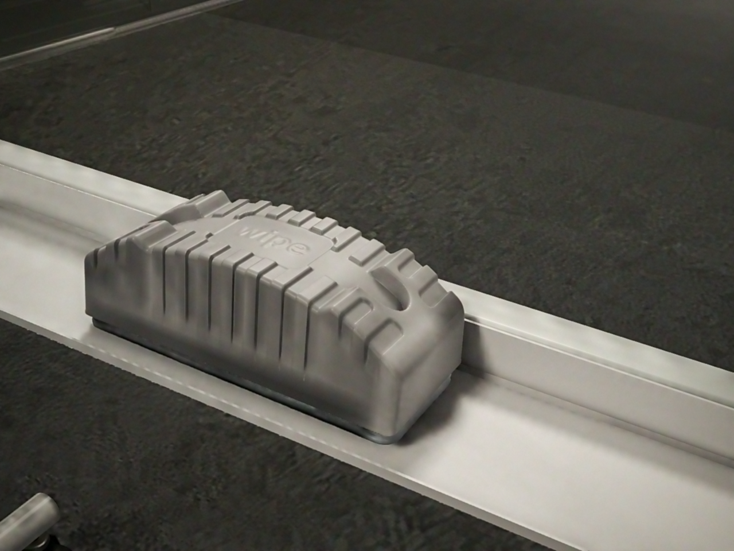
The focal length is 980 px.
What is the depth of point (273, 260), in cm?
34.8
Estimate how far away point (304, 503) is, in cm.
127.3
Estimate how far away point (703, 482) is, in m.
0.33
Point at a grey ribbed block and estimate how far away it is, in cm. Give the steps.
Pixel: (238, 322)
Opposite edges: (121, 234), (453, 371)
Size in the image = sqrt((453 - 121)**2 + (371 - 234)**2) = 359 px
Physical size ~ 13.1 cm
Distance from the camera = focal length * physical size / size in the image = 980 * 13.1 / 359 = 35.8 cm
